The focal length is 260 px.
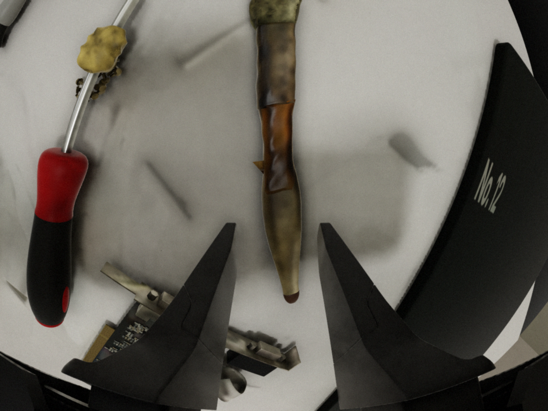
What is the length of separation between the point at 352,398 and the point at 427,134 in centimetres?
13.2

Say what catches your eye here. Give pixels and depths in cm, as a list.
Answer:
- brown stick (283, 197): 11.2 cm

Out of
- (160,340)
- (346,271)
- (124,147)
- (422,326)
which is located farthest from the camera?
(422,326)

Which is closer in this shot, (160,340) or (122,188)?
(160,340)

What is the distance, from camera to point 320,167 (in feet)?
0.39

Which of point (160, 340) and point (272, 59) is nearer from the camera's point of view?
point (160, 340)

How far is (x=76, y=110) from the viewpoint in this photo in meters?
0.08

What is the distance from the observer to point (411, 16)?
9.9 cm

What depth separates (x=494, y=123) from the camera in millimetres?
115

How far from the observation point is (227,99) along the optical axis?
10.3cm

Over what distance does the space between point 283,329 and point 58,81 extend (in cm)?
19.1

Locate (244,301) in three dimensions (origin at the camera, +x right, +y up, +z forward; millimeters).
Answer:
(-17, -55, 141)

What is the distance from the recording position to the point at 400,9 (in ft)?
0.32

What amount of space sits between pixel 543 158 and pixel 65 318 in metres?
0.40

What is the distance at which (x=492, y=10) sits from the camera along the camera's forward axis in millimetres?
99

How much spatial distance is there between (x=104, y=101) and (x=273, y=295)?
0.13 m

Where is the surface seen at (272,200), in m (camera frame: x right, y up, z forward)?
(-0.001, 0.002, 0.112)

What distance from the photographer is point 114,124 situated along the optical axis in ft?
0.32
